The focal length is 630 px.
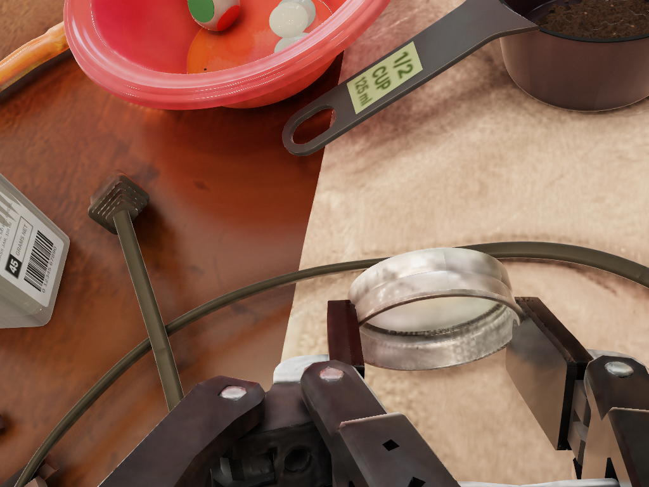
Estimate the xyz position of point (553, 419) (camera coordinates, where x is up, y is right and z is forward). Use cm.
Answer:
(-3.8, 5.0, 13.8)

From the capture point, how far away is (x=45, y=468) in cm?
20.8

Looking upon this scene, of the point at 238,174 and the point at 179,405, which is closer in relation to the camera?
the point at 179,405

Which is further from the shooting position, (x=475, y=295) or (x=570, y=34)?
(x=570, y=34)

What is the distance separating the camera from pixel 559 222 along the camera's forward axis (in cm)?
22.3

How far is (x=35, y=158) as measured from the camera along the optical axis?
295mm

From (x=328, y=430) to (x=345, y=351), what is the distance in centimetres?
3.2

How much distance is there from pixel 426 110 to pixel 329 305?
127 millimetres

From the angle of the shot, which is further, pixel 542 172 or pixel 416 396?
pixel 542 172

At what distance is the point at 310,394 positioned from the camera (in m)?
0.116

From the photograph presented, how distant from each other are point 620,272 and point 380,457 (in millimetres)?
136

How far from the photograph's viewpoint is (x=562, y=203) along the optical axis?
22.6 cm

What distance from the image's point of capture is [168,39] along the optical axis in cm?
30.2

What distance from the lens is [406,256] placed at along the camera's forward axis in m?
0.151

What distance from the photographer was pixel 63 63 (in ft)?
1.062

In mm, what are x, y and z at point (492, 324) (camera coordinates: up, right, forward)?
(-22, 46, 173)

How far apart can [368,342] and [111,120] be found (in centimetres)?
18.6
